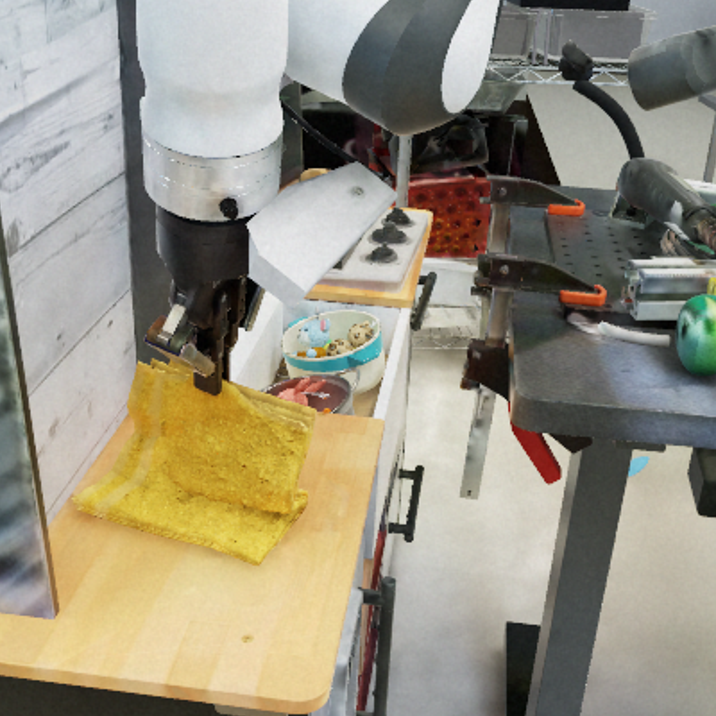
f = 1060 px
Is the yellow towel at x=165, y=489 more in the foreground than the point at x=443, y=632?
yes

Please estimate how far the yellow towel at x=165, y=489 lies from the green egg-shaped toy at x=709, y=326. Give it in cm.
44.9

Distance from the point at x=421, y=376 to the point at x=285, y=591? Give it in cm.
169.1

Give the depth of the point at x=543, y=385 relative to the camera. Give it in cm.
77.6

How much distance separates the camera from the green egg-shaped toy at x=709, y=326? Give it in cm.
77.6

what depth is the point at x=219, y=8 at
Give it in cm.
57.4

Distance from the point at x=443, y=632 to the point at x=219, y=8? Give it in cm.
124.1

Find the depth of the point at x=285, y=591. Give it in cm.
78.4

